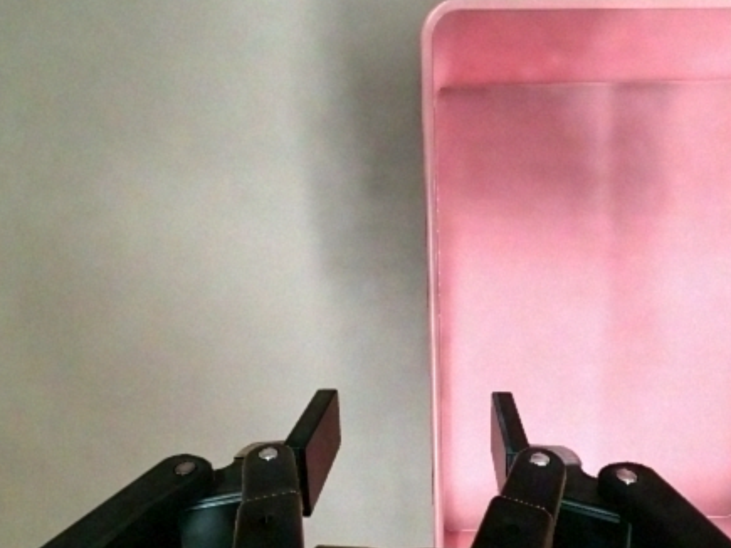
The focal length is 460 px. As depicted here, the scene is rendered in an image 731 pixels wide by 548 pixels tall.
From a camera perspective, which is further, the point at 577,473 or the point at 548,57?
the point at 548,57

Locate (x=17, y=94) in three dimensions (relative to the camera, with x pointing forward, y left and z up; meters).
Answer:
(0.288, 0.195, 0.102)

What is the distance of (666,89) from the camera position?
0.253 m

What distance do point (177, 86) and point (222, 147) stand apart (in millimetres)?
40

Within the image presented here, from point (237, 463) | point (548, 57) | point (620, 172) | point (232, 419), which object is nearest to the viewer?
point (237, 463)

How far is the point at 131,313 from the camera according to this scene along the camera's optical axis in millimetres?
308

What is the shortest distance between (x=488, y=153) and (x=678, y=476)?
0.864ft

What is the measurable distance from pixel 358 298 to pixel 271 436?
0.114 m

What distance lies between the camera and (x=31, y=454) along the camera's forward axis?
33.2 cm

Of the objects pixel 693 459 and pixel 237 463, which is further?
pixel 693 459

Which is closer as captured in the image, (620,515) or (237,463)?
(620,515)

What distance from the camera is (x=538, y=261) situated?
276 mm

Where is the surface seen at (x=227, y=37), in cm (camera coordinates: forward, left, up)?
(27.2, 7.5, 13.3)

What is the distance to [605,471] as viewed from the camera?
97 millimetres

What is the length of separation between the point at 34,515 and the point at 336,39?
1.227 feet

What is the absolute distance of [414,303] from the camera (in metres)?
0.292

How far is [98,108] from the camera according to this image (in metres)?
0.286

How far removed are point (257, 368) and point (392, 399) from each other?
9.1cm

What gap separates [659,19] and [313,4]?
18.0cm

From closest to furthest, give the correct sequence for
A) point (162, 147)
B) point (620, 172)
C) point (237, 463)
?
point (237, 463)
point (620, 172)
point (162, 147)

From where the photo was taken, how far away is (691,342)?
27.7 centimetres

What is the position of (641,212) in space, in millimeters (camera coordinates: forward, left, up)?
(265, -173, 38)

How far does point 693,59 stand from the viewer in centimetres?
21.5
